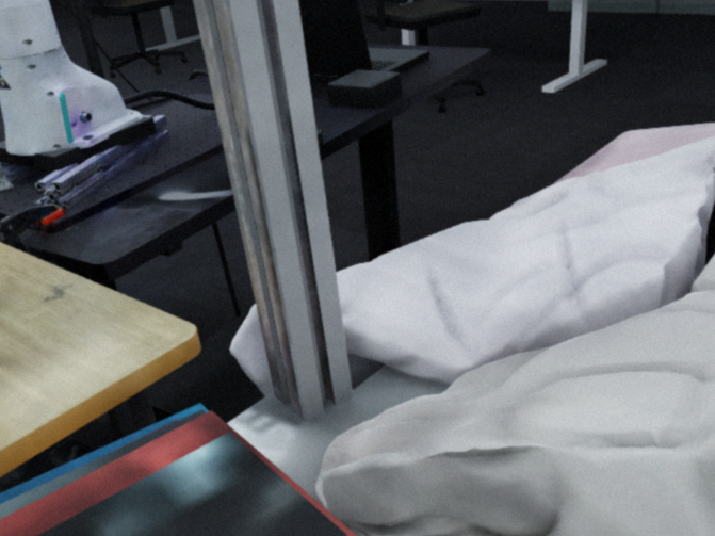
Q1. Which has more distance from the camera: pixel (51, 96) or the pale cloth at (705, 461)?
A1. Pixel (51, 96)

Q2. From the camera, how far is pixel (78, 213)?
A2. 110.2 cm

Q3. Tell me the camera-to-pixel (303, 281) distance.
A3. 59.8 cm

